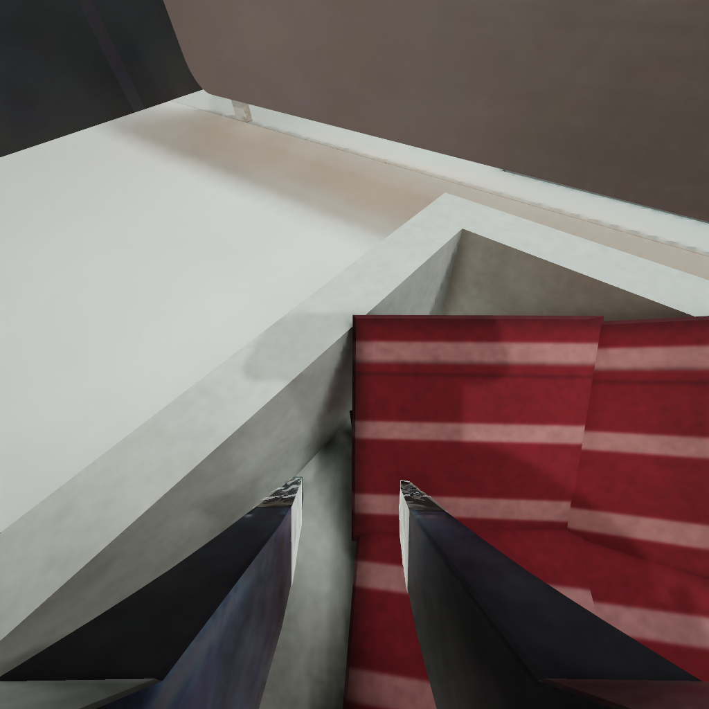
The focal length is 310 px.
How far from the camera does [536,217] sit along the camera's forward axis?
24.4cm

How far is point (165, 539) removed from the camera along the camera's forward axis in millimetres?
84

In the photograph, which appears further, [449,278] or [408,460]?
[449,278]

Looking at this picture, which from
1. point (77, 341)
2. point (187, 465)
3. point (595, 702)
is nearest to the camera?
point (595, 702)

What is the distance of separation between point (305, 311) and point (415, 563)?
7.8 centimetres

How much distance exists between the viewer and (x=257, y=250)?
9.36 inches

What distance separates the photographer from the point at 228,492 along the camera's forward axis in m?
0.096

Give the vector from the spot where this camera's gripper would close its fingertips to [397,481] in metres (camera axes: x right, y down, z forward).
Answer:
(0.015, 0.002, 0.015)

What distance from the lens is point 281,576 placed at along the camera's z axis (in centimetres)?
6.2

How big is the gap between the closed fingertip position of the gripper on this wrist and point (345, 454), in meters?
0.050

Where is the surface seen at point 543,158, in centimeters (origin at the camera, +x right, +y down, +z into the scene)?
(13.8, -14.2, 22.5)

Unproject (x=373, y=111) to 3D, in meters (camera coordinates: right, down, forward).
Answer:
(0.017, -0.222, 0.283)

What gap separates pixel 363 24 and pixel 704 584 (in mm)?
371

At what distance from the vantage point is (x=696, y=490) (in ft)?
0.291

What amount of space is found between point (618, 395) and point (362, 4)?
319 mm

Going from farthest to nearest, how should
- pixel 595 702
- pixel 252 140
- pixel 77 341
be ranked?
pixel 252 140 → pixel 77 341 → pixel 595 702

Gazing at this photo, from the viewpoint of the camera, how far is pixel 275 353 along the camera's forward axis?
9.7 cm

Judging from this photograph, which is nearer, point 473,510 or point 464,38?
point 473,510

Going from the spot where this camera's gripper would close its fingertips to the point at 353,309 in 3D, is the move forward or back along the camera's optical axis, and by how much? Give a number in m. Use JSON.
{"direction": "forward", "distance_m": 0.019}

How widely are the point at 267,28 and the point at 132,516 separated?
0.416m

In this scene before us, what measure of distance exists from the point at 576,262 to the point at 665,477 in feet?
0.246

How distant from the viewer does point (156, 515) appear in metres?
0.076

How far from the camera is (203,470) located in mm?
81

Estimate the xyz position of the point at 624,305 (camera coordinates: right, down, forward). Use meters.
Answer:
(0.095, -0.017, 0.108)

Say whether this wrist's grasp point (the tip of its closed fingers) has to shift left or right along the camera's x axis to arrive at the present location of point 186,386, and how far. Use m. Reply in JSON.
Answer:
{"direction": "left", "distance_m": 0.091}

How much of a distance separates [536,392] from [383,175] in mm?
275

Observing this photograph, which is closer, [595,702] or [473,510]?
[595,702]
